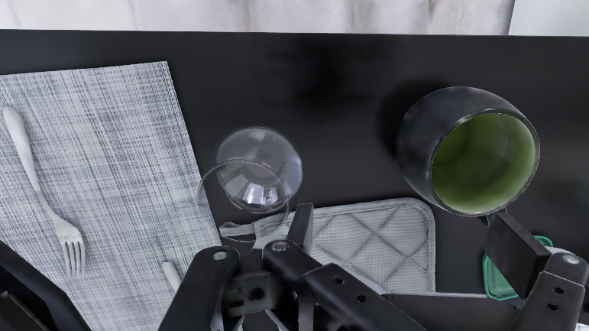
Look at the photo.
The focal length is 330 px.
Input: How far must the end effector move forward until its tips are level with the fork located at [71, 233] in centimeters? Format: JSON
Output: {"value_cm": 16.3}
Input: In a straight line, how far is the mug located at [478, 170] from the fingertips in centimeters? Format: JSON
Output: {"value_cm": 19.9}
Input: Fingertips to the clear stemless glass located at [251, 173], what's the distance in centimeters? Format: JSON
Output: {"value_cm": 21.6}
